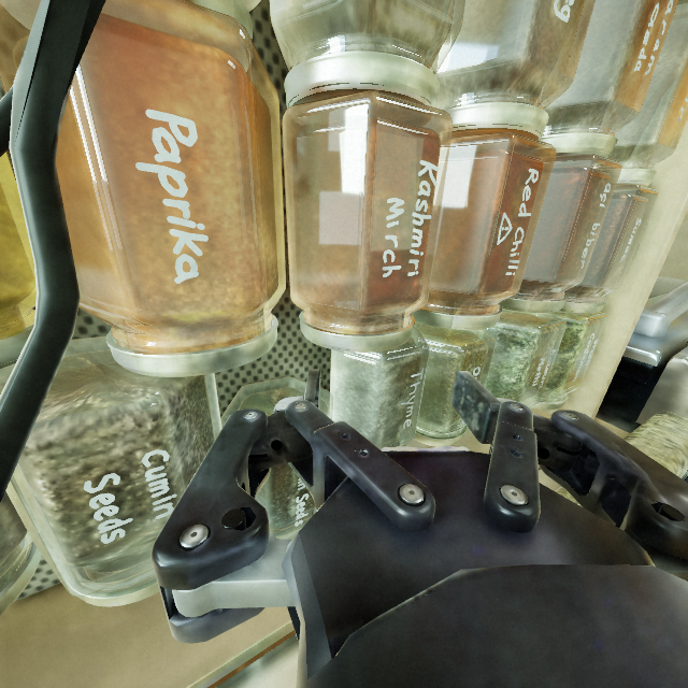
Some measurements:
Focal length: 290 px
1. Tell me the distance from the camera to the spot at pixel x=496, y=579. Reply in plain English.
3.7 cm, roughly.
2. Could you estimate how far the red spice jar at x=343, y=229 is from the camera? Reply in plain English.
Looks like 11.4 cm.
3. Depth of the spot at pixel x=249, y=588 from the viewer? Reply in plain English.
Maybe 6.3 cm.
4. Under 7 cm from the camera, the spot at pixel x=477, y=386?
No
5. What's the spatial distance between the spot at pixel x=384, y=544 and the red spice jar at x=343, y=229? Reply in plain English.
Around 10.3 cm.
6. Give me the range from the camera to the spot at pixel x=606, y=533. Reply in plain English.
I'd estimate 6.9 cm.
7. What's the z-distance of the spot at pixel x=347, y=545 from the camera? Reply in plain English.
I'd estimate 6.5 cm.
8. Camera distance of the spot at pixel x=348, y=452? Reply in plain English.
It's roughly 8.4 cm from the lens.
